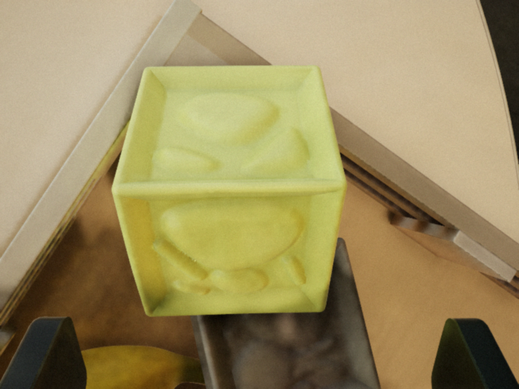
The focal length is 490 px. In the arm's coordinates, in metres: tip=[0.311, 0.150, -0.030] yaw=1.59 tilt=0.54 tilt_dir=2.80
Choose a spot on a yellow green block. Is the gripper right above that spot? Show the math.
Yellow green block: at (228, 182)
Spot straight below the gripper: (238, 282)
Error right in the picture ≈ -0.006 m
Error up in the picture ≈ 0.029 m
Picture right, in the arm's axes = (cos(yaw), sin(yaw)) = (cos(1.59), sin(1.59)) = (-0.019, 1.000)
Picture up, in the arm's axes = (-sin(yaw), cos(yaw)) = (-1.000, -0.019)
Move = error right × picture right + error up × picture up = -0.006 × (-0.019, 1.000) + 0.029 × (-1.000, -0.019) = (-0.029, -0.007) m
New position = tip + move = (0.311, 0.150) + (-0.029, -0.007) = (0.282, 0.143) m
Distance to move = √((-0.029)² + (-0.007)²) = 0.030 m
Lined up (within 0.02 m)? 0.030 ≥ 0.02, so no
